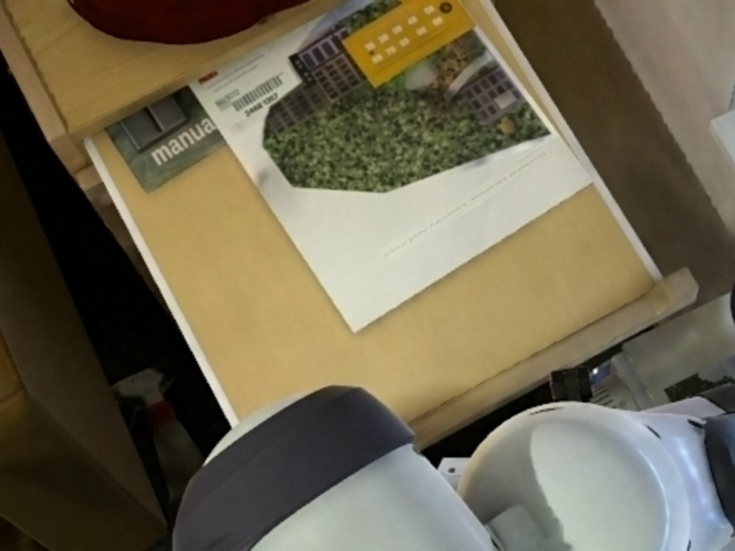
**Question:** Give the depth of the brochure seen at (450, 143) relative to the camera. [m] Leave out the unit.
**Answer:** 1.48

**Question:** Give the depth of the open drawer seen at (510, 329) relative to the camera. [m] Leave out the unit.
**Answer:** 1.42

**Question:** Give the depth of point (265, 39) relative to the camera. [m] Leave out the unit.
**Answer:** 1.49

